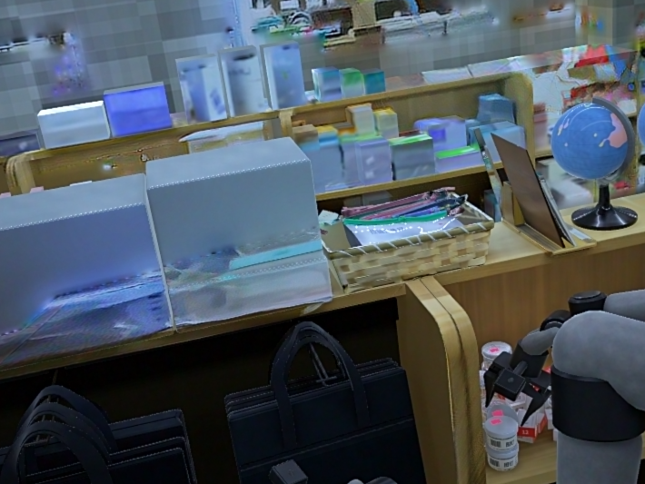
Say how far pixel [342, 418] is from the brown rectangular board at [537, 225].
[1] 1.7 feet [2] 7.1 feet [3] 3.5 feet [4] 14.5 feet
1
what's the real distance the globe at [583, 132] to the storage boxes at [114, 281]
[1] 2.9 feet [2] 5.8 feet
1
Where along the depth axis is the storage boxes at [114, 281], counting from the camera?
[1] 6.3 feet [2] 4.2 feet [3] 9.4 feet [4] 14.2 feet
2
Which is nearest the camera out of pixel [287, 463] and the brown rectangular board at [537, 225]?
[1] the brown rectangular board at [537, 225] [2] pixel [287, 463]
2
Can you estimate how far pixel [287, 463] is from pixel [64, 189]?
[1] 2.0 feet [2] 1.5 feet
1
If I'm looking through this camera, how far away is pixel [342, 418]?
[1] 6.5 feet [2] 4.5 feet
2
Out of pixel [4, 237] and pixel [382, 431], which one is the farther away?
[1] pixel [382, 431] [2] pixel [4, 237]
1
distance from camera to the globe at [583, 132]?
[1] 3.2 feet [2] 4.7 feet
2
